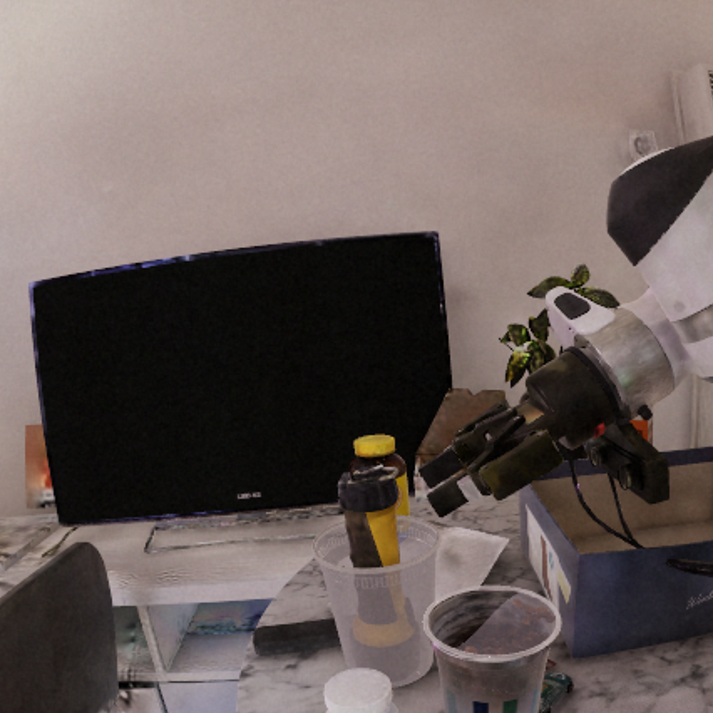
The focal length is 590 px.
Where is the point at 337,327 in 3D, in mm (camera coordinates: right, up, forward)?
(-41, 63, 1269)

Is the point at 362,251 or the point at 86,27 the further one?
the point at 86,27

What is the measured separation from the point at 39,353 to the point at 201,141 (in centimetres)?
66.0

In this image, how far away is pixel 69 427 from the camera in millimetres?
1245

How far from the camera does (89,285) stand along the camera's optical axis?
1.25m

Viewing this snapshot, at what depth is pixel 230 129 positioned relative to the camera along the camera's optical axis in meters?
1.43

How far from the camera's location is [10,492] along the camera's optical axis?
1473 millimetres

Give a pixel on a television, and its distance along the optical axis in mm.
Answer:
[161, 385], 1254 mm

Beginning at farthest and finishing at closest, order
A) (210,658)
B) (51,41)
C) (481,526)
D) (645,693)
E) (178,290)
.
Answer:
1. (51,41)
2. (178,290)
3. (210,658)
4. (481,526)
5. (645,693)

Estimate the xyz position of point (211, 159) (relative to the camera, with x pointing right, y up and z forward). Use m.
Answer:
(-0.367, 0.507, 1.438)

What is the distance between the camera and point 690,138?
1485mm

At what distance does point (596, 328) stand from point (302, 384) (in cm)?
87.2

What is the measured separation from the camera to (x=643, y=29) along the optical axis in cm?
148.4

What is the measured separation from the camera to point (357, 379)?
1272 mm

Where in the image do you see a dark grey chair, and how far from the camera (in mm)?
(61, 653), 693 mm

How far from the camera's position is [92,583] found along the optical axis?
2.646ft

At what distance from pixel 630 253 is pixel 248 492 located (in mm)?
1041

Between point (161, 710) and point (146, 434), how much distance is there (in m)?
0.61

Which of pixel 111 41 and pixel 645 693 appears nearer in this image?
pixel 645 693
